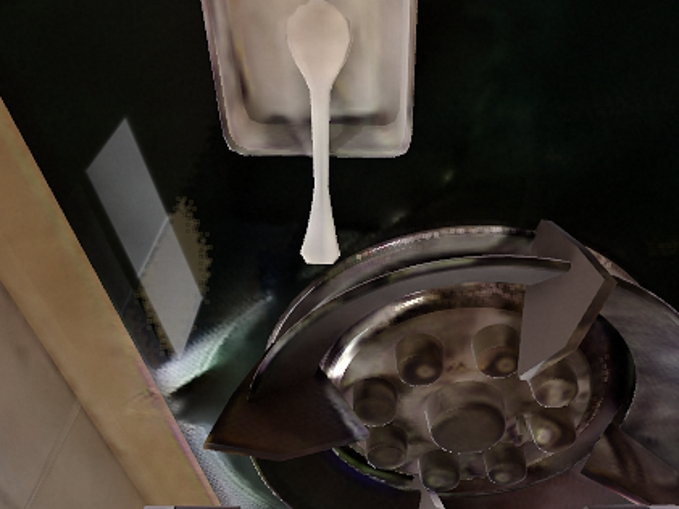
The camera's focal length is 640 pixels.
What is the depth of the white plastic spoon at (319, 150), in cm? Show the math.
Actual span ~ 8.9 cm
Endpoints: (319, 0), (319, 263)
Span in pixels = 263 - 0 = 263 px
Depth = focal length * actual span / span in pixels = 640 * 8.9 / 263 = 21.7 cm
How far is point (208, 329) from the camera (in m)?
0.342
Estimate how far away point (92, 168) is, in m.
0.280
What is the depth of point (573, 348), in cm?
25.1
